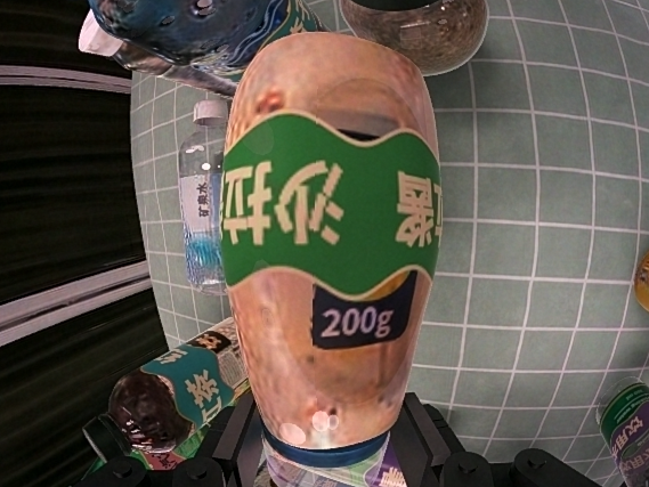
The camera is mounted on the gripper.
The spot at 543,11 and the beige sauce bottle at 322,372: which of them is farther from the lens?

The spot at 543,11 is further away.

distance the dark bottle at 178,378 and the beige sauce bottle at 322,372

I get 148 millimetres.

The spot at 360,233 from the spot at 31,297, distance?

~616 millimetres

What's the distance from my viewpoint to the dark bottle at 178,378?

163 millimetres or so.

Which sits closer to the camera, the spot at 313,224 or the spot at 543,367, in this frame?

The spot at 313,224 is nearer the lens.

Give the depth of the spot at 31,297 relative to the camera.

Roughly 332 millimetres from the viewpoint.

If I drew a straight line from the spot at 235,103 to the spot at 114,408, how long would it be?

My estimate is 188 millimetres.

